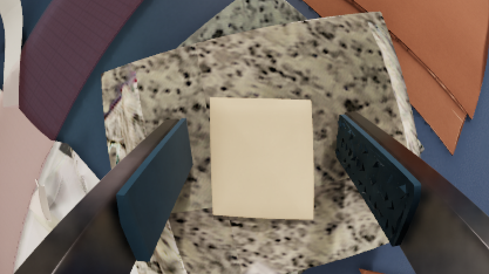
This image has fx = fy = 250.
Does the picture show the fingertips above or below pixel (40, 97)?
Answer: below
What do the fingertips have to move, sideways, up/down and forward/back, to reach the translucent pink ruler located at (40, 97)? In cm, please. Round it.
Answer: left 17 cm / up 1 cm / forward 5 cm
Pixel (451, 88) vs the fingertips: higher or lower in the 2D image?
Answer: higher
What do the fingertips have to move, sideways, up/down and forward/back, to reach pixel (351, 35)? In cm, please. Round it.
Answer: right 4 cm / up 4 cm / forward 3 cm
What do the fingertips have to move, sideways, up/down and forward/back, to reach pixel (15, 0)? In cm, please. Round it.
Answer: left 23 cm / up 10 cm / forward 8 cm
